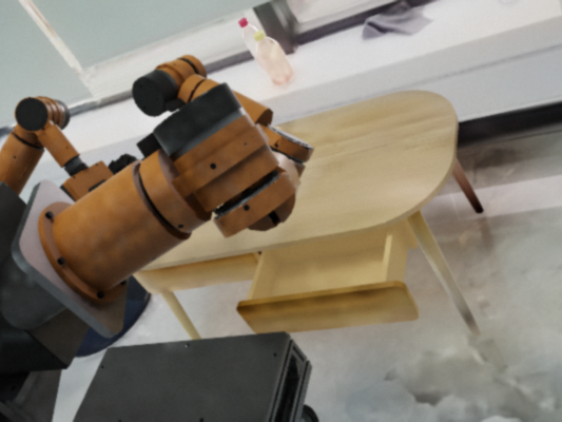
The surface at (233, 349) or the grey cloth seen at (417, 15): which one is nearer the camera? The surface at (233, 349).
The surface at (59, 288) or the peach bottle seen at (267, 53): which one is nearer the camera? The surface at (59, 288).
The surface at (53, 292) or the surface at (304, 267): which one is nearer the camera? The surface at (53, 292).
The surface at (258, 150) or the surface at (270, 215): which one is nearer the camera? The surface at (258, 150).
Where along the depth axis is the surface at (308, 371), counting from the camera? 4.9 ft.
